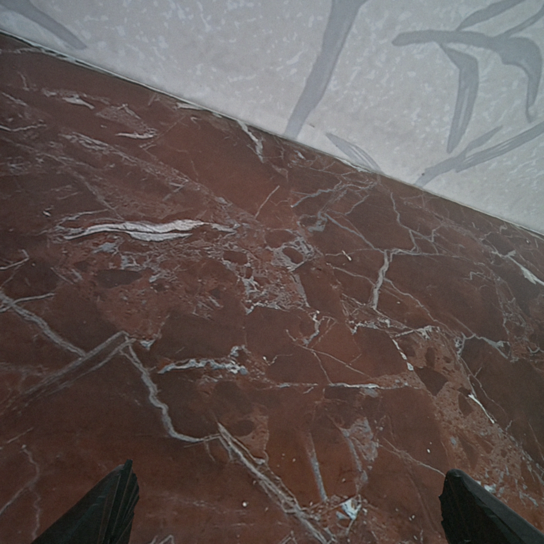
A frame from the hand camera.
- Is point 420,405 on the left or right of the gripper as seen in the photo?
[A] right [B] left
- [A]
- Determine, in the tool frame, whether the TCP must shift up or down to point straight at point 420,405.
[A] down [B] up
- [A]
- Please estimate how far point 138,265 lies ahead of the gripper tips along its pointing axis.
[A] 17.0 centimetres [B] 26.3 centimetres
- [A]
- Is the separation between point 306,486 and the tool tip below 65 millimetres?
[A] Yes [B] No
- [B]
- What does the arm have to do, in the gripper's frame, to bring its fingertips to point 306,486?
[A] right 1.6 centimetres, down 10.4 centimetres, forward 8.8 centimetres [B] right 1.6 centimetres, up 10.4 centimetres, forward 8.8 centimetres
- [A]
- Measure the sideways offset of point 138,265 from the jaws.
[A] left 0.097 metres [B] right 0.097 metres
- [A]
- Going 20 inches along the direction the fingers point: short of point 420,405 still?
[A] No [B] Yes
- [A]
